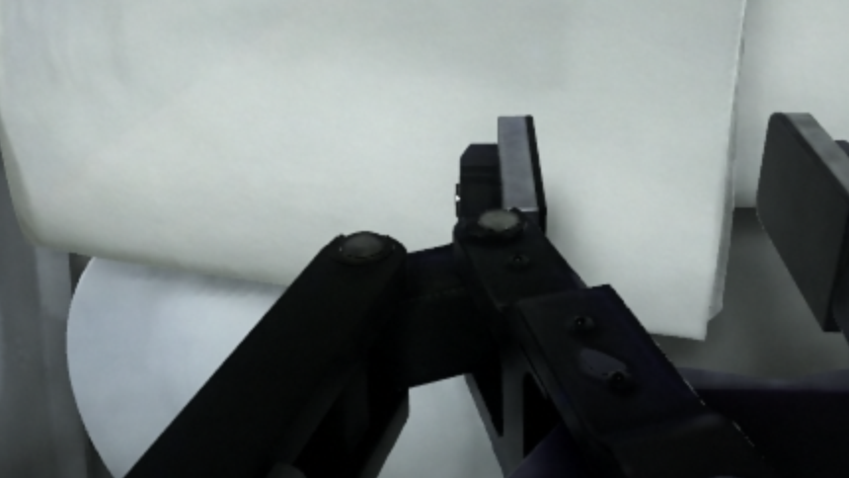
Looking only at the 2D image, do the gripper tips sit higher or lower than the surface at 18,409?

The gripper tips are higher in the 2D image.

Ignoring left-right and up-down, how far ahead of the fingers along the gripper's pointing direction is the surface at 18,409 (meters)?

Estimated 0.120 meters.

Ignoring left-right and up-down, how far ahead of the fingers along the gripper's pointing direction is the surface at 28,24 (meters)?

Estimated 0.077 meters.

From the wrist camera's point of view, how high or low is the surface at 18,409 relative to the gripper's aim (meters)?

I'd say 0.179 meters down.

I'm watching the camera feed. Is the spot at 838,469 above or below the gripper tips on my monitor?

The spot at 838,469 appears below the gripper tips in the picture.

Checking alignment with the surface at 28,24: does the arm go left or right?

Confirmed: left.

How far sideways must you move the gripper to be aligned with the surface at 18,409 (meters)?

0.214 meters left, roughly.

